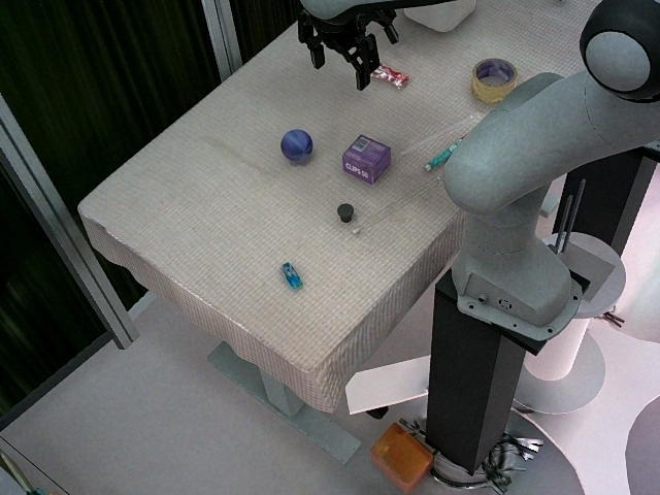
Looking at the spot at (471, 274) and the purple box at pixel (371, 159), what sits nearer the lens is the spot at (471, 274).
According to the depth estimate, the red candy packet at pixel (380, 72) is 5.6 feet from the camera.
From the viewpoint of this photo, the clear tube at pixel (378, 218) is 4.8 feet away.
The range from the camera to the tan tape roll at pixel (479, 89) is 5.3 feet.
